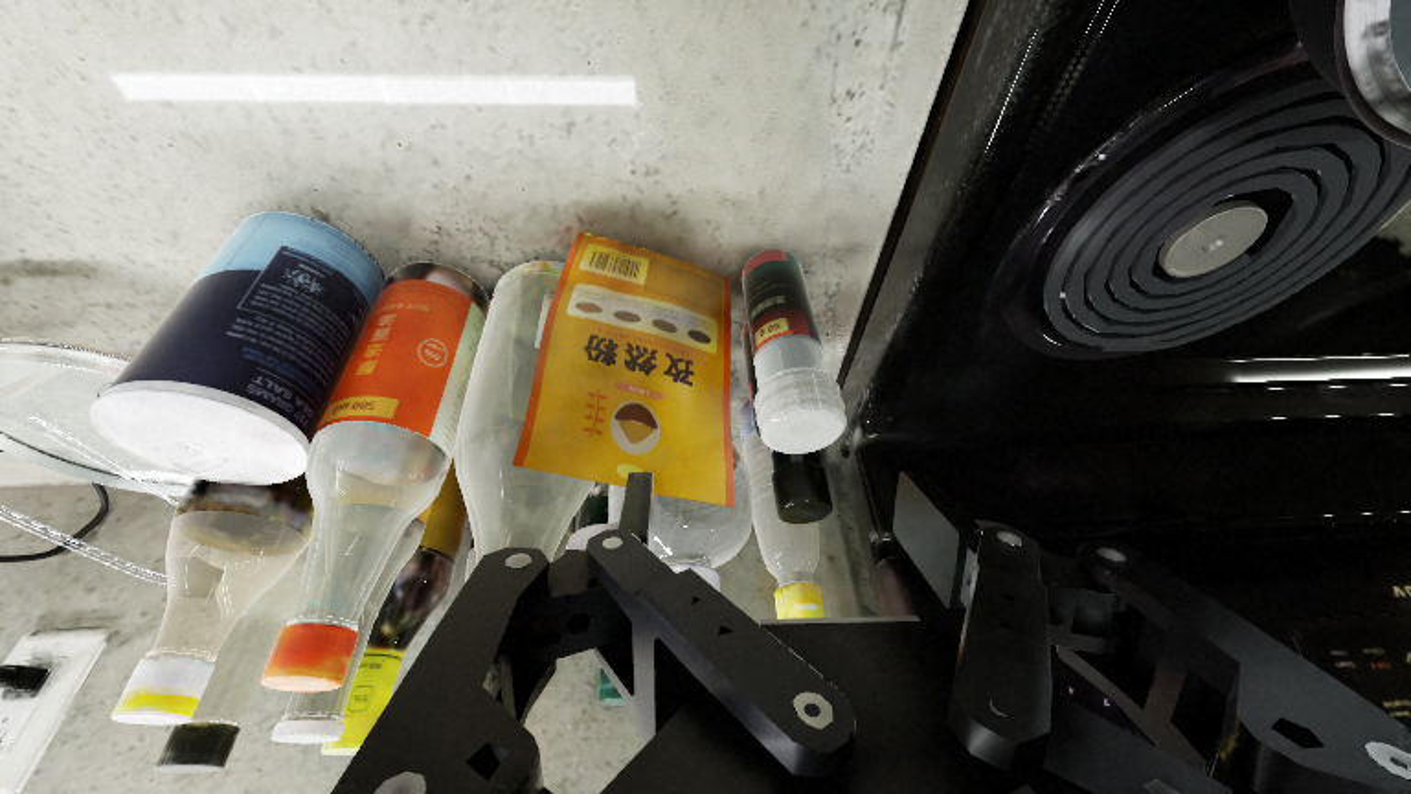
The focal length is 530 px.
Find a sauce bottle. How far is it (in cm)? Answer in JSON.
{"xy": [394, 443], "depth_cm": 27.4}
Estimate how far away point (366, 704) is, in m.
0.322
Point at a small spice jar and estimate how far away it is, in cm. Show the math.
Pixel: (792, 337)
Edges: (748, 321), (811, 309)
Size in the image = sqrt((811 - 748)^2 + (321 - 309)^2) = 64 px
Physical size ≈ 4.0 cm
Distance = focal length * physical size / size in the image = 530 * 4.0 / 64 = 33.1 cm
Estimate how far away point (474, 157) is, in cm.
30.3
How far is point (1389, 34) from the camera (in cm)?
15.9
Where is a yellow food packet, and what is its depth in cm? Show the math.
Pixel: (642, 370)
Edges: (540, 347), (731, 386)
Size in the image = sqrt((731 - 540)^2 + (386 - 347)^2) = 195 px
Physical size ≈ 11.6 cm
Distance = focal length * physical size / size in the image = 530 * 11.6 / 195 = 31.5 cm
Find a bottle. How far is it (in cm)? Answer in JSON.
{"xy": [237, 528], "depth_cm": 29.2}
